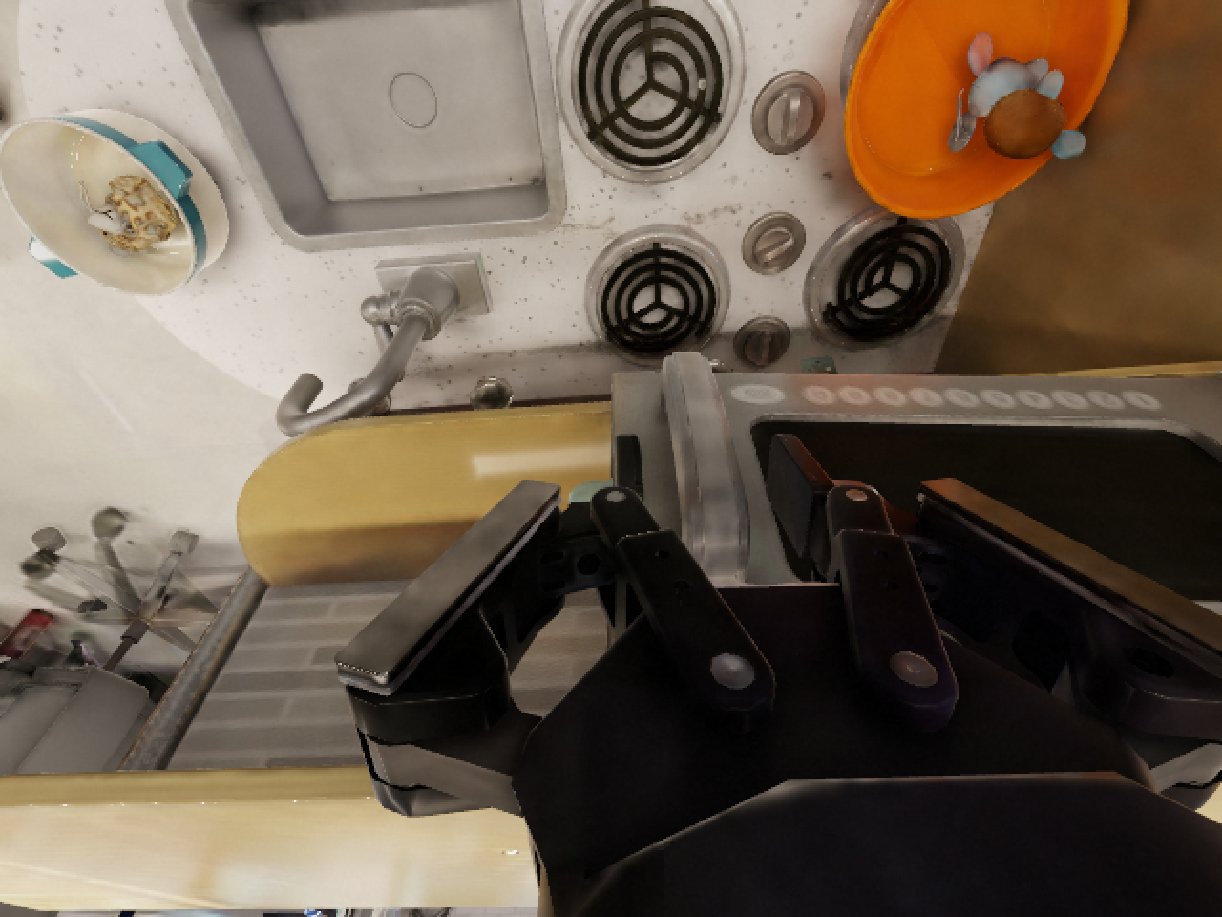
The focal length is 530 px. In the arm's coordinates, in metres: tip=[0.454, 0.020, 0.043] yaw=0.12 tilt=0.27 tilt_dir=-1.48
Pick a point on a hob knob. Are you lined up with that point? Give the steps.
Hob knob: at (789, 125)
Going straight down, the gripper lands at: (683, 358)
Error right in the image ≈ 0.098 m
Error up in the image ≈ 0.037 m
Image right, in the arm's axes = (cos(yaw), sin(yaw)) = (cos(0.12), sin(0.12)) = (0.993, 0.120)
Image up, in the arm's axes = (-sin(yaw), cos(yaw)) = (-0.120, 0.993)
Move = error right × image right + error up × image up = 0.098 × (0.993, 0.120) + 0.037 × (-0.120, 0.993) = (0.093, 0.049) m
New position = tip + move = (0.454, 0.020) + (0.093, 0.049) = (0.547, 0.069) m
Length of the move = √(0.093² + 0.049²) = 0.105 m
Lined up (within 0.02 m)? 0.105 ≥ 0.02, so no
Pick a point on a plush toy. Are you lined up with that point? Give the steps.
Plush toy: at (1035, 113)
Going straight down, the gripper lands at: (683, 358)
Error right in the image ≈ 0.233 m
Error up in the image ≈ 0.051 m
Image right, in the arm's axes = (cos(yaw), sin(yaw)) = (cos(0.12), sin(0.12)) = (0.993, 0.120)
Image up, in the arm's axes = (-sin(yaw), cos(yaw)) = (-0.120, 0.993)
Move = error right × image right + error up × image up = 0.233 × (0.993, 0.120) + 0.051 × (-0.120, 0.993) = (0.225, 0.079) m
New position = tip + move = (0.454, 0.020) + (0.225, 0.079) = (0.679, 0.099) m
Length of the move = √(0.225² + 0.079²) = 0.238 m
Lined up (within 0.02 m)? 0.238 ≥ 0.02, so no
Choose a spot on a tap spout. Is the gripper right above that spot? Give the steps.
Tap spout: at (296, 423)
Going straight down, the gripper lands at: (683, 358)
Error right in the image ≈ -0.240 m
Error up in the image ≈ -0.102 m
Image right, in the arm's axes = (cos(yaw), sin(yaw)) = (cos(0.12), sin(0.12)) = (0.993, 0.120)
Image up, in the arm's axes = (-sin(yaw), cos(yaw)) = (-0.120, 0.993)
Move = error right × image right + error up × image up = -0.240 × (0.993, 0.120) + (-0.102) × (-0.120, 0.993) = (-0.226, -0.130) m
New position = tip + move = (0.454, 0.020) + (-0.226, -0.130) = (0.228, -0.110) m
Length of the move = √((-0.226)² + (-0.130)²) = 0.261 m
Lined up (within 0.02 m)? 0.261 ≥ 0.02, so no
